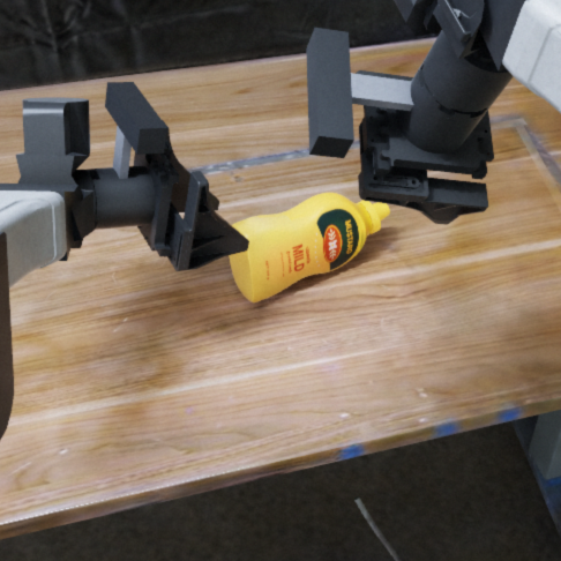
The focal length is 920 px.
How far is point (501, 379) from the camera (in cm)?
96.5
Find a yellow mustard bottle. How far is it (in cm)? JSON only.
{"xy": [299, 239], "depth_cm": 100.9}
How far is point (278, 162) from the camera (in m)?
1.235
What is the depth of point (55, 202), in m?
0.715
